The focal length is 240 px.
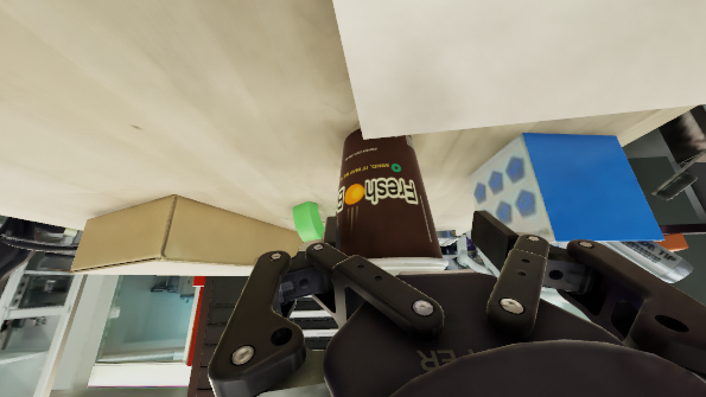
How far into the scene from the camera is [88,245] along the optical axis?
14.24 inches

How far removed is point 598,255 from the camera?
0.099 m

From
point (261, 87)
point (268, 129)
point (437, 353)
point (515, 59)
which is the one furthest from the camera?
point (268, 129)

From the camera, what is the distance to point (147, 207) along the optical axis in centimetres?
32.6

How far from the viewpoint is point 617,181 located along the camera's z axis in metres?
0.198

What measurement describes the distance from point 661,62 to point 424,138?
0.129 meters

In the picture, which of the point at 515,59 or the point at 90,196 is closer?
the point at 515,59

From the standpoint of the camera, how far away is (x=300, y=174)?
0.898 ft

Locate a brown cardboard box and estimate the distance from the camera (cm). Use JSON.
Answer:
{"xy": [145, 239], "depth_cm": 30.7}

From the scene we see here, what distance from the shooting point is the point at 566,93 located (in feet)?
0.377

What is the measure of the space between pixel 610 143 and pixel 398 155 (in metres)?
0.193

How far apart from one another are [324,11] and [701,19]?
138 millimetres

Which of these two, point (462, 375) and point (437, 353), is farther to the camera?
point (437, 353)

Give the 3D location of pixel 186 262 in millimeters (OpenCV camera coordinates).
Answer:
(-218, 84, 322)

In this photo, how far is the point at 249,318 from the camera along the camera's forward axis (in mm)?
76

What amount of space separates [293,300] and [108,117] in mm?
192

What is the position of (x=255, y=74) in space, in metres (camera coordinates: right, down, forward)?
(-0.057, -0.073, 0.144)

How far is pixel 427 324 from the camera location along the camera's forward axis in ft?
0.217
